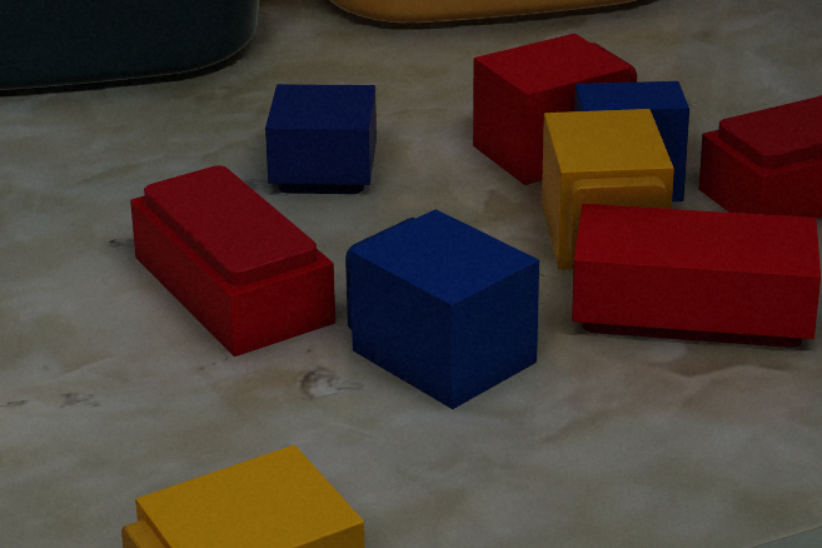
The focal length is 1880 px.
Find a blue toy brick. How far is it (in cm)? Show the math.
Location: (414, 272)
Edges: (345, 260), (536, 354)
Size in pixels = √((536 − 345)² + (354 − 260)²) = 213 px
Real size ≈ 5.6 cm
Distance from the camera = focal length × real size / size in pixels = 1880 × 5.6 / 213 = 49.4 cm
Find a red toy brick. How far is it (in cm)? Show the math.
Location: (708, 287)
Edges: (692, 340), (700, 210)
Size in pixels = √((700 − 692)² + (340 − 210)²) = 130 px
Real size ≈ 3.7 cm
Distance from the camera = focal length × real size / size in pixels = 1880 × 3.7 / 130 = 53.5 cm
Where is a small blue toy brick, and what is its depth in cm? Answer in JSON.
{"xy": [325, 158], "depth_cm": 57.7}
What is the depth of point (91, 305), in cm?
53.1
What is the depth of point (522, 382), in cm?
49.1
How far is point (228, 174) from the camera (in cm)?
54.7
